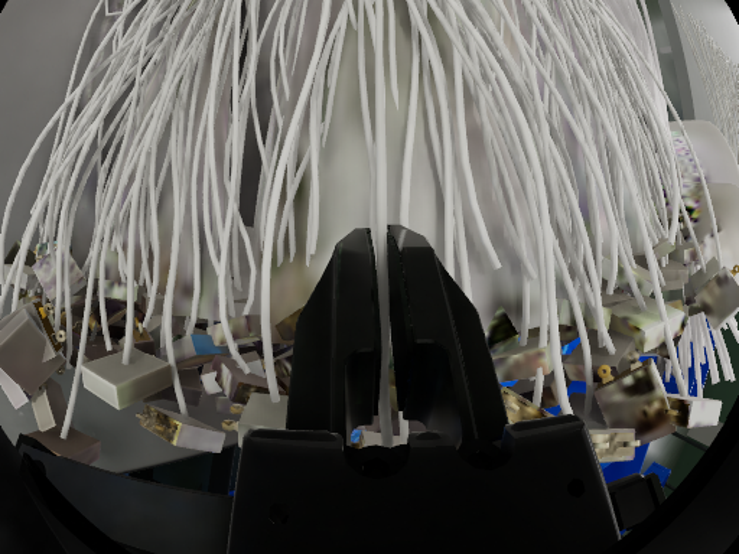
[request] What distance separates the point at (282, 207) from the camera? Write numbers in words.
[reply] twenty centimetres
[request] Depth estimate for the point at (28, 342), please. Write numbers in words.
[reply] ten centimetres
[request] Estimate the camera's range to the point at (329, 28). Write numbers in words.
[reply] eighteen centimetres
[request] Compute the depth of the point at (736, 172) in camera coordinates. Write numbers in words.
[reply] nineteen centimetres
